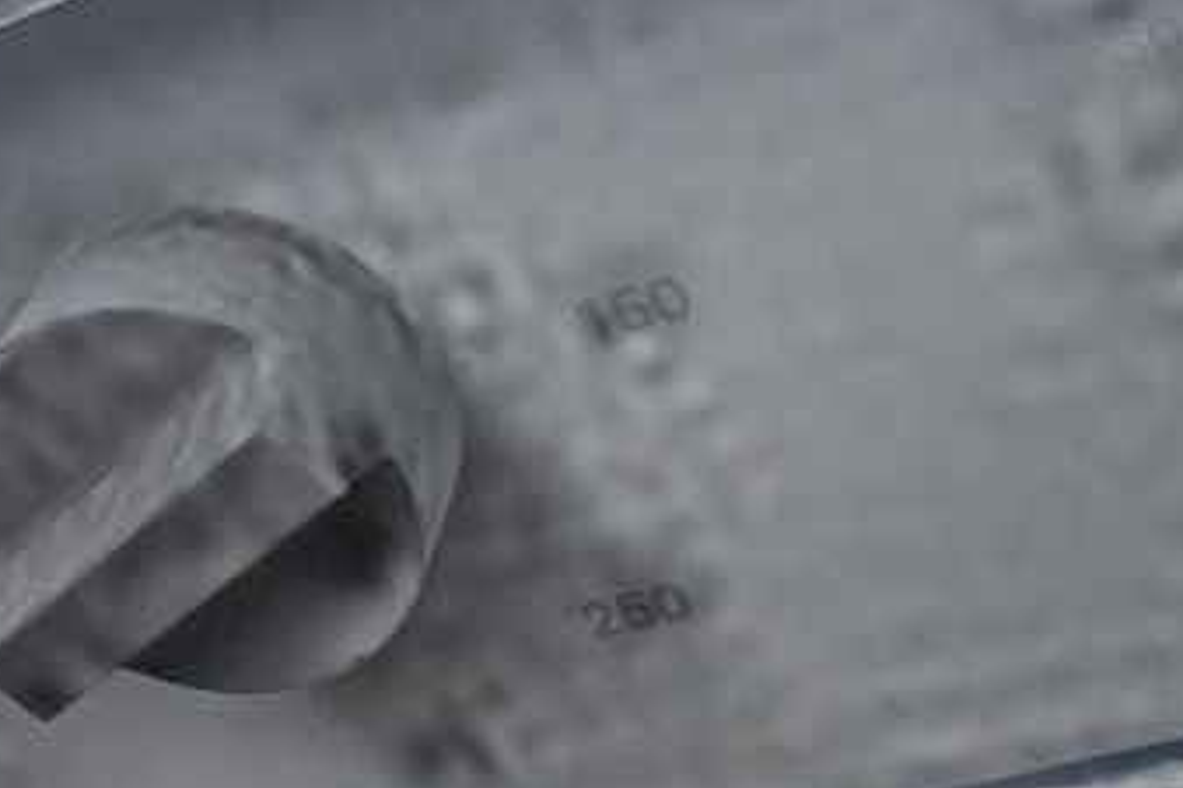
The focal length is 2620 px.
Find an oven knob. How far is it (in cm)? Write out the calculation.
Location: (141, 502)
Edge pixels: (192, 206), (230, 693)
Size in pixels = sqrt((230 - 192)**2 + (693 - 206)**2) = 488 px
Real size ~ 4.1 cm
Distance = focal length * real size / size in pixels = 2620 * 4.1 / 488 = 22.0 cm
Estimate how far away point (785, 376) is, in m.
0.202
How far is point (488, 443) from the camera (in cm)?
21.4
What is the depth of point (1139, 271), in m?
0.187
